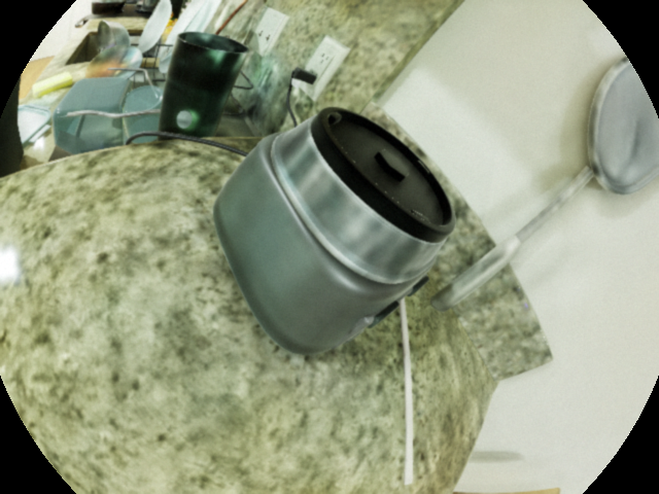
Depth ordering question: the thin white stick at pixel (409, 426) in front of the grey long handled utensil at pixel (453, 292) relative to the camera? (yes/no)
yes
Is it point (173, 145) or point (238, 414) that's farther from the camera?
Of point (173, 145) and point (238, 414), the one farther from the camera is point (173, 145).
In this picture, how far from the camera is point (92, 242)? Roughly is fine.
The camera's distance to point (92, 242) comes out to 5 in.
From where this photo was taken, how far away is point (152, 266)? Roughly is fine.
In camera coordinates, point (152, 266) has a depth of 6 in.
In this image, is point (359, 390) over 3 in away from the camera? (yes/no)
yes
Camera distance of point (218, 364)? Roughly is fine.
The distance between the lens and point (218, 364) is 5 in.
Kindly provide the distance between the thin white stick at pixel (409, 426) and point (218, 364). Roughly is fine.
Measured point to point, the thin white stick at pixel (409, 426) and point (218, 364) are 7 in apart.
